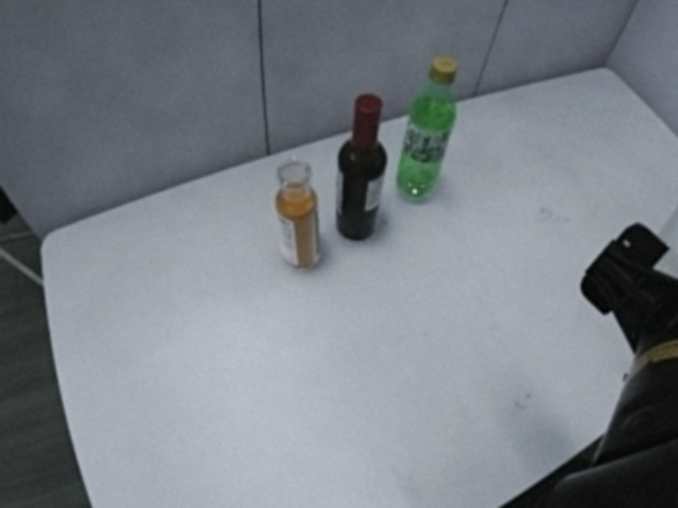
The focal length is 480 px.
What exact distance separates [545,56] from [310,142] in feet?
1.622

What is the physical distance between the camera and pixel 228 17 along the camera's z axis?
0.512 m

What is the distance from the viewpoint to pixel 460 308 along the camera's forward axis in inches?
24.67

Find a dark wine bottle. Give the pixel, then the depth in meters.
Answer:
(351, 204), 0.599 meters

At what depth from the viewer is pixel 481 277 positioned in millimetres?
650

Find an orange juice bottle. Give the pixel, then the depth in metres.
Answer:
(290, 225), 0.553 metres

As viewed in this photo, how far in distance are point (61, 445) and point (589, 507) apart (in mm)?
1487

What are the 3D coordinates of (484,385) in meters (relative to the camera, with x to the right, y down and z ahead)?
(0.179, 0.169, 0.573)

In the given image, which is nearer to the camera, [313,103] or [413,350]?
[413,350]

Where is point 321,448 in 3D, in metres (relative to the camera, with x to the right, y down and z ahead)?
(-0.025, 0.228, 0.535)

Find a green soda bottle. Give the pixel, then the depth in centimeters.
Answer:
(431,129), 57.0 centimeters

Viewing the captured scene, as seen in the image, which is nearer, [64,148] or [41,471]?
[64,148]

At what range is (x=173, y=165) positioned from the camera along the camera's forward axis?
2.237ft

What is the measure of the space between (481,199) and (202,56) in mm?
459

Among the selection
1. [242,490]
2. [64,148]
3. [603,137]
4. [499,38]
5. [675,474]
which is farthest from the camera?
[603,137]

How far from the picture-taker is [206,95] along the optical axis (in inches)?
23.61

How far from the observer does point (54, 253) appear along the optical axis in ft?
2.133

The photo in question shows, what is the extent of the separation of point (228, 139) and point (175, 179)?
0.109m

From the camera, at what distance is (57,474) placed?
3.744ft

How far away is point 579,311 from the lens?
622mm
